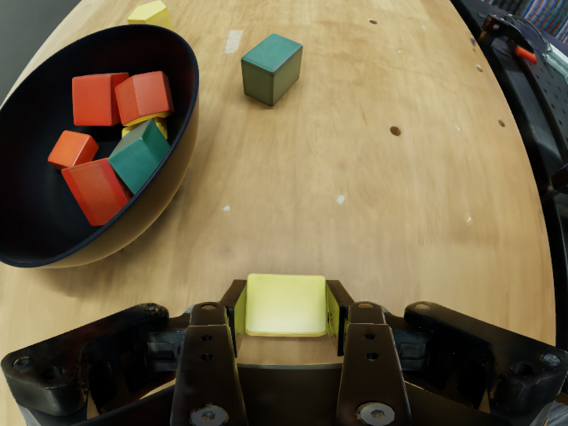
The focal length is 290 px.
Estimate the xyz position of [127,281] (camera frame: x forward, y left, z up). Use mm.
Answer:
(157, 98, -42)

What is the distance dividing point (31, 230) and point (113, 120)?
0.320ft

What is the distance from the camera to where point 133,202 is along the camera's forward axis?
10.4 cm

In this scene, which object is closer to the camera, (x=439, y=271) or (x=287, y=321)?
(x=287, y=321)

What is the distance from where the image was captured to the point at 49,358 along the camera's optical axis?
0.044m

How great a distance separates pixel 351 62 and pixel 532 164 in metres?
0.223

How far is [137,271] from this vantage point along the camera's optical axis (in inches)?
6.26

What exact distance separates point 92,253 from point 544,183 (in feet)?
1.208

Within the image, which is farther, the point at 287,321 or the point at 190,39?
the point at 190,39

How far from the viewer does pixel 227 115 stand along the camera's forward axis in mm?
201

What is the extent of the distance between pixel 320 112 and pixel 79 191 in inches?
6.91

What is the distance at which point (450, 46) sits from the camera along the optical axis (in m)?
0.254

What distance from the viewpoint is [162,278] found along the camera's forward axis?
158 millimetres

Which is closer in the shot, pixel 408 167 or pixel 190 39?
pixel 408 167

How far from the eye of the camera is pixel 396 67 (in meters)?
0.230

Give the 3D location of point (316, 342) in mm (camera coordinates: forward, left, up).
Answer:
(149, -18, -73)

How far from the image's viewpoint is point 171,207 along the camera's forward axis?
17.5 cm

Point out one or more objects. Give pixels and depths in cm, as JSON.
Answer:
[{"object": "teal cube", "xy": [276, 64], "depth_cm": 17.2}, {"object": "red block", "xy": [131, 92], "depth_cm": 15.1}, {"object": "yellow block", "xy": [272, 311], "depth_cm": 12.3}]
